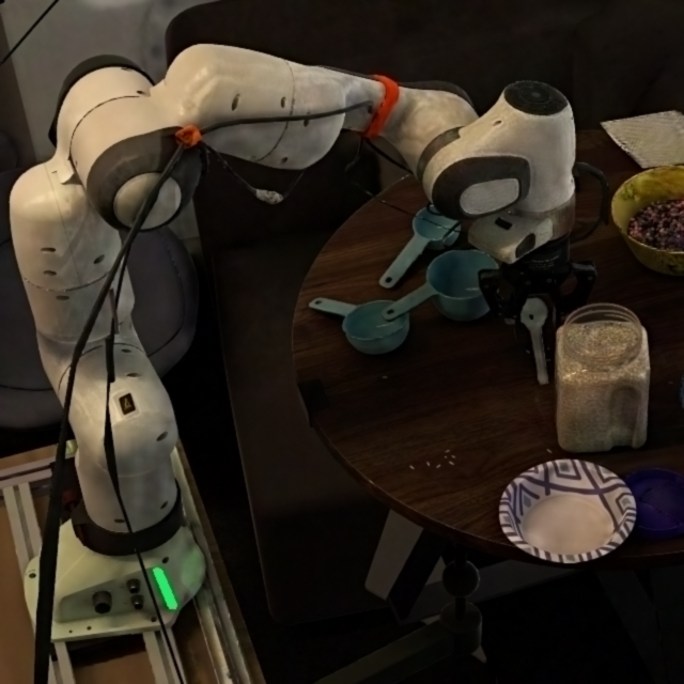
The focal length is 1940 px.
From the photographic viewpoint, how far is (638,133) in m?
2.651

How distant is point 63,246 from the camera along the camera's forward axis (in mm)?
1972

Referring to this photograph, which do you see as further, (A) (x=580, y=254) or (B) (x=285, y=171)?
(B) (x=285, y=171)

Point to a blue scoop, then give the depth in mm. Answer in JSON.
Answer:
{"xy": [361, 333], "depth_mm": 2393}

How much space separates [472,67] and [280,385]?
671 mm

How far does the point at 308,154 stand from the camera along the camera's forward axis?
199.4cm

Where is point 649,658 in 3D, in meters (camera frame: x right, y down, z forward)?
(0.399, 0.411, 2.520)

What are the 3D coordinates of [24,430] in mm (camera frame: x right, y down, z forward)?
(-529, 147, 3232)

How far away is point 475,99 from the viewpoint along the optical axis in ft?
11.557

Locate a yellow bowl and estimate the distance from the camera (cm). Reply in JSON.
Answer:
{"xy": [665, 181], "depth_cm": 249.6}

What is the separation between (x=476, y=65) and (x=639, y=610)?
1.246m

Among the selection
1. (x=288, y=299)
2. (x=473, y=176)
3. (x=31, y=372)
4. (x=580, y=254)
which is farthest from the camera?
(x=288, y=299)

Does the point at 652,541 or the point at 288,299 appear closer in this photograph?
the point at 652,541

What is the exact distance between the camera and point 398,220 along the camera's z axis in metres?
2.554

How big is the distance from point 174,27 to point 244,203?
0.345 metres

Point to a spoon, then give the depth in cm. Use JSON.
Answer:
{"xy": [535, 335], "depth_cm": 236.3}

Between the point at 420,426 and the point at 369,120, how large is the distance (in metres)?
0.373

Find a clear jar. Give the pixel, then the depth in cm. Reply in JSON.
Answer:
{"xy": [593, 393], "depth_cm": 215.4}

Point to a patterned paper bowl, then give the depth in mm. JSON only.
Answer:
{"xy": [565, 504], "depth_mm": 2167}

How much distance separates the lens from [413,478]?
7.269 feet

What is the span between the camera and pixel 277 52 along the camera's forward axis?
11.303 feet

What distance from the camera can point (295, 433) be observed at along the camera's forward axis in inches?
128.67

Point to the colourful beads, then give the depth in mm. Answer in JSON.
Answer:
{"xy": [649, 217], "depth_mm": 2480}
